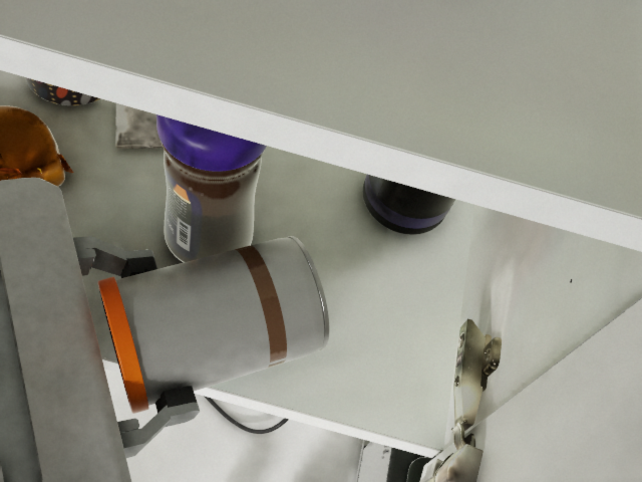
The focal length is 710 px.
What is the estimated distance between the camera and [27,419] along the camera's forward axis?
330 mm

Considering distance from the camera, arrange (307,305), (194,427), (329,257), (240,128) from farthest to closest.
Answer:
(194,427) > (329,257) > (307,305) > (240,128)

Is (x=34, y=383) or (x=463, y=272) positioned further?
(x=463, y=272)

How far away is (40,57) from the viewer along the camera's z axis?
0.24 meters

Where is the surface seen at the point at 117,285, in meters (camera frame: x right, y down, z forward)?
(-0.110, 0.024, 0.382)

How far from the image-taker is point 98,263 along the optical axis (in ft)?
1.35

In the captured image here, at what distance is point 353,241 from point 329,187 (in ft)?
0.17

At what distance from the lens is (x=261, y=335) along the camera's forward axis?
38.5 centimetres

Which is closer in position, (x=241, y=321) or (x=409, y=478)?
(x=241, y=321)

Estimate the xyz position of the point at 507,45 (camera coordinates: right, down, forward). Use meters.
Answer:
(0.074, -0.077, 0.280)

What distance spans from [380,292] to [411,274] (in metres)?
0.03

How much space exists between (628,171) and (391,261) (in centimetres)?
27.8

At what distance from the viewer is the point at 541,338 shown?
13.64 inches

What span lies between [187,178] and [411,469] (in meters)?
0.60

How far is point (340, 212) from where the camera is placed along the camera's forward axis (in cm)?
54.0

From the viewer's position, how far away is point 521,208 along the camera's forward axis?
0.842ft

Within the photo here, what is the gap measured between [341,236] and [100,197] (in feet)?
0.58

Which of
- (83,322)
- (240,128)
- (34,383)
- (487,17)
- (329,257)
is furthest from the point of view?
(329,257)

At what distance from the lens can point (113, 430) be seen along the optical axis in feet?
1.12

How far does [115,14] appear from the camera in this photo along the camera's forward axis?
25.4 cm

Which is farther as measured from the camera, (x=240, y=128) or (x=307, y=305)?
(x=307, y=305)

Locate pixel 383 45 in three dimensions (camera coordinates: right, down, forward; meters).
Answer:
(0.024, -0.074, 0.269)

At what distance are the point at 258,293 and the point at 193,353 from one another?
47mm
